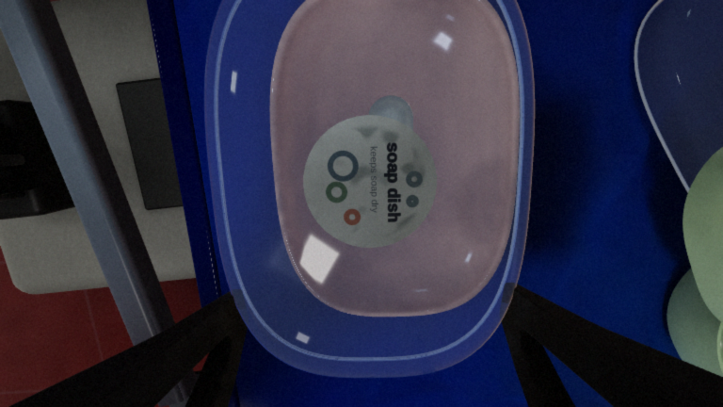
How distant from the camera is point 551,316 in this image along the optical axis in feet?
0.273

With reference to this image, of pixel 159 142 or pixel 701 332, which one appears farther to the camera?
pixel 159 142

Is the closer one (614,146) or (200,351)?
(200,351)

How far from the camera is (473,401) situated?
0.623 feet

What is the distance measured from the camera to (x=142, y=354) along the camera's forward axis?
0.230ft

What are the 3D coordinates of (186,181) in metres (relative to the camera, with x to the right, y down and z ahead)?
(-0.086, -0.011, 0.169)

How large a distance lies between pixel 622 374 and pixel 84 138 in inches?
16.76

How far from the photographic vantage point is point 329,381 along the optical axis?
18.9 centimetres

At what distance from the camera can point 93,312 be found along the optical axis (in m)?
0.819

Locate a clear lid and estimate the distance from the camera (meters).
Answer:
(299, 196), 0.092 meters

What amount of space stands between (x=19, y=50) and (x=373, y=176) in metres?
0.406

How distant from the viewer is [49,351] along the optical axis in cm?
84.2

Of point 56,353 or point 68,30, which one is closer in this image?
point 68,30

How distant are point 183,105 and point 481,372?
206 millimetres

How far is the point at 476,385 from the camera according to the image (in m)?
0.188

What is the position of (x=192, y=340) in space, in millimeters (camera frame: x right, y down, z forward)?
(-40, 33, 82)

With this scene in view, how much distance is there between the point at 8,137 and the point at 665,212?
67.3 centimetres

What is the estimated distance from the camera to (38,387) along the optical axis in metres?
0.862
